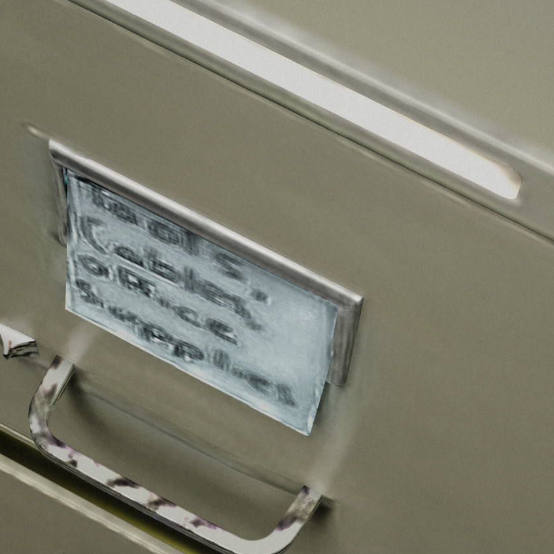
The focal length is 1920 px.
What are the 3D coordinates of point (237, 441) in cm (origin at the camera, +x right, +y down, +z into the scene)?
(-1.2, 4.9, 57.5)

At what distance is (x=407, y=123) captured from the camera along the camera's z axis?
374mm

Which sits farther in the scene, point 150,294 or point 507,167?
point 150,294

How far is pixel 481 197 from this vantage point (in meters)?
0.38

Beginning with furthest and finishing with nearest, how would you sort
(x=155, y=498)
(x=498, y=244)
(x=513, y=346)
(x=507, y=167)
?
(x=155, y=498) → (x=513, y=346) → (x=498, y=244) → (x=507, y=167)

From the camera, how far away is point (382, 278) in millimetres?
437

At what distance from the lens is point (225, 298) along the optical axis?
1.584ft

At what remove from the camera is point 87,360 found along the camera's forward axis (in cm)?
58.2

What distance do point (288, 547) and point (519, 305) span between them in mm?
182

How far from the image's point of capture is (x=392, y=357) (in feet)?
1.54

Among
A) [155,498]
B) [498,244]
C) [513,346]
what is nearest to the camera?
[498,244]

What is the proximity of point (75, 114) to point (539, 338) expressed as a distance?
0.12m

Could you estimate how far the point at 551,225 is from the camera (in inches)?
14.92

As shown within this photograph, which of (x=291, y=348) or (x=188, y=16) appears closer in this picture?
(x=188, y=16)

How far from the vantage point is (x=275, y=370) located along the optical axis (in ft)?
1.64

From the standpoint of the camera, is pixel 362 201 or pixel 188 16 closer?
pixel 188 16

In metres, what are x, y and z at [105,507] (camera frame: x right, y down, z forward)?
(-0.061, 0.082, 0.685)

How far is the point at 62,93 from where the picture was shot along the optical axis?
440 millimetres

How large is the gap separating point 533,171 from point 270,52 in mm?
57

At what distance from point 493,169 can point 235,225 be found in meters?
0.10

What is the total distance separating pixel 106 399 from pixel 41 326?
0.04 m

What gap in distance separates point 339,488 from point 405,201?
0.18 meters

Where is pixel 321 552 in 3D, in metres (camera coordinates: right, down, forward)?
(0.014, 0.089, 0.623)
